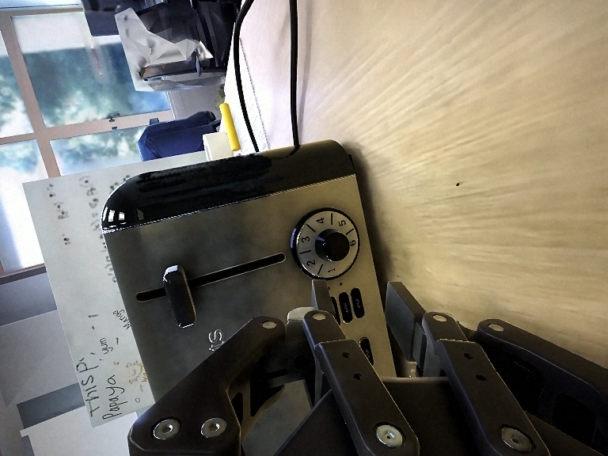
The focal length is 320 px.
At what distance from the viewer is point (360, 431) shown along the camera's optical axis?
6.6 centimetres

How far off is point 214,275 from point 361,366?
141 millimetres

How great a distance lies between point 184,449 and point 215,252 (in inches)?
5.77

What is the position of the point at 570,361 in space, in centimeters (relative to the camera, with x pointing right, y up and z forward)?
(8.0, -4.0, 9.7)

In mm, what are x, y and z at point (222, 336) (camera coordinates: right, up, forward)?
(-53, -70, 210)

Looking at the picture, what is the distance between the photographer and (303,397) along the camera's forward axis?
23.1 centimetres

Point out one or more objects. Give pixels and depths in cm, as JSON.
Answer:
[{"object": "toaster power cord", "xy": [292, 16], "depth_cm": 26.0}, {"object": "yellow marker", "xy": [227, 119], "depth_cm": 65.1}]

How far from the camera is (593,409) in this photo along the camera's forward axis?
0.087m

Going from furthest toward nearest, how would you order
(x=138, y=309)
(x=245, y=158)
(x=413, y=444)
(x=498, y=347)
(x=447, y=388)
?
(x=245, y=158)
(x=138, y=309)
(x=498, y=347)
(x=447, y=388)
(x=413, y=444)

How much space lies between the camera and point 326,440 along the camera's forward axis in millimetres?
72

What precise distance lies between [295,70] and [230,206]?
159mm

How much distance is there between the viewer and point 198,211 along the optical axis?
7.92 inches

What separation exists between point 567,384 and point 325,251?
134mm

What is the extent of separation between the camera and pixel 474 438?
0.231 ft

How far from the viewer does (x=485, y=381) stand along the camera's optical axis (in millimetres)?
82

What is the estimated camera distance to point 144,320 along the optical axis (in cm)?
20.0

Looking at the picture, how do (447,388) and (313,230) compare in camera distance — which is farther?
(313,230)

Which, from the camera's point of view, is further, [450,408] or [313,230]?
[313,230]
